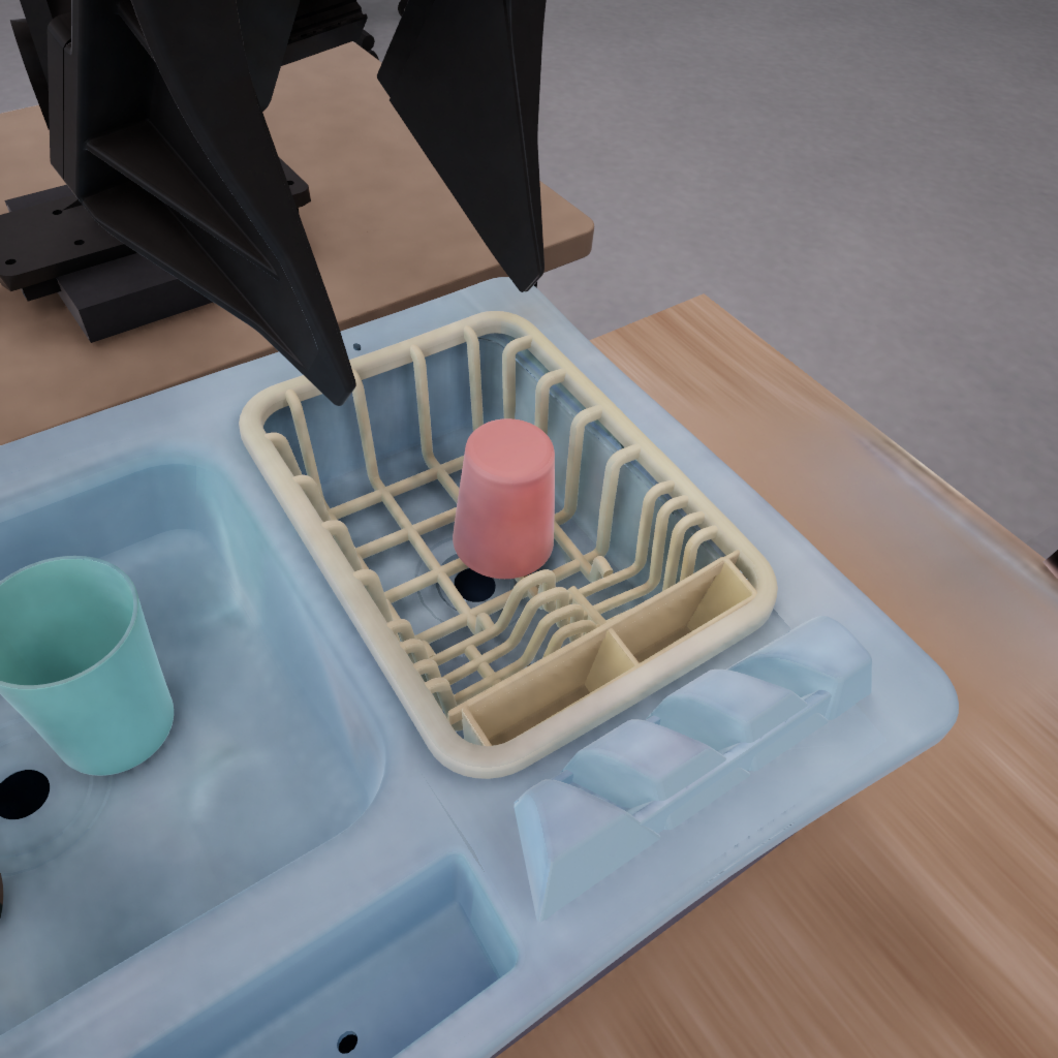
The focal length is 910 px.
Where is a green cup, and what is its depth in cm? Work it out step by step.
Location: (86, 649)
Edge pixels: (41, 561), (111, 774)
Size in the image = √((111 - 41)² + (774 - 561)²) = 224 px
True size ≈ 7.6 cm
Depth = focal length × true size / size in the image = 910 × 7.6 / 224 = 30.9 cm
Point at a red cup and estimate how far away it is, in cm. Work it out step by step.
Location: (506, 510)
Edge pixels: (501, 578), (507, 418)
Size in the image = √((507 - 501)² + (578 - 418)²) = 160 px
True size ≈ 6.4 cm
Depth = focal length × true size / size in the image = 910 × 6.4 / 160 = 36.4 cm
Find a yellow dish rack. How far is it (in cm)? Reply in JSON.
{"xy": [713, 602], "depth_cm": 32.2}
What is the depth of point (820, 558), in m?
0.324
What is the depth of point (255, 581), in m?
0.340
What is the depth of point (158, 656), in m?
0.344
